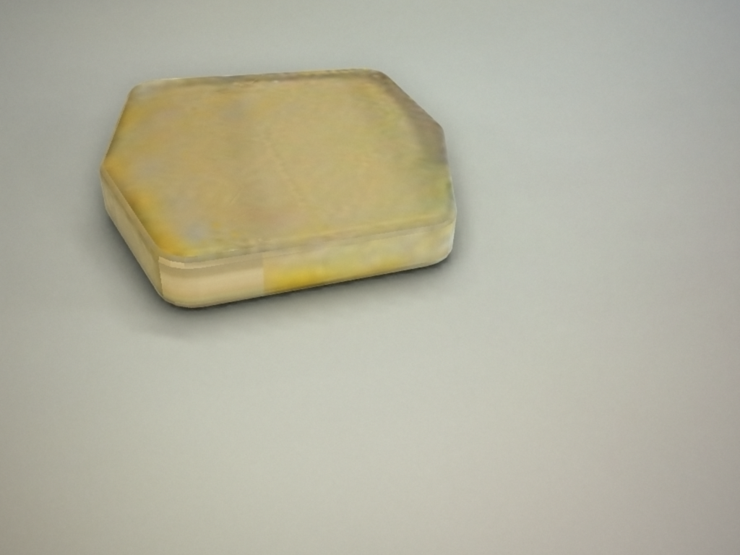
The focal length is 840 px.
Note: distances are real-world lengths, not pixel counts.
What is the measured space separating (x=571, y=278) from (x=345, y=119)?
0.191 feet

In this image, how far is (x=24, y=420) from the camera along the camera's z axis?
123mm

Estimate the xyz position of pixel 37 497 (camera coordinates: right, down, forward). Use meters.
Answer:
(-0.045, 0.029, 0.113)

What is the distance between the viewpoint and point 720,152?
19.6cm

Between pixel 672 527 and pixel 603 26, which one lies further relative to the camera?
pixel 603 26

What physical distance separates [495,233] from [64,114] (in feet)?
0.346

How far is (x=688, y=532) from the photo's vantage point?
4.45 inches

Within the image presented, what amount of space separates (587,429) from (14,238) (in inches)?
4.29

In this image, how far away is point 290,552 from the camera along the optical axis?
0.108 meters

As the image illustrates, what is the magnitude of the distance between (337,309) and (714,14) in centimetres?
19.1

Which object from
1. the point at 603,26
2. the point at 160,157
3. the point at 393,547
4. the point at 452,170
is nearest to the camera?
the point at 393,547

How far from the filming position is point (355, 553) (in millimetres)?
108

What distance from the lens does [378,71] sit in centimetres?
19.7

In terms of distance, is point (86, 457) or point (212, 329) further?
point (212, 329)

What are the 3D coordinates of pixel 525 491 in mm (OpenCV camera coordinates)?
(22, 30, 117)

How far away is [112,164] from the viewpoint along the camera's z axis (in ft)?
0.518

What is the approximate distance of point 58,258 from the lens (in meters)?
0.154
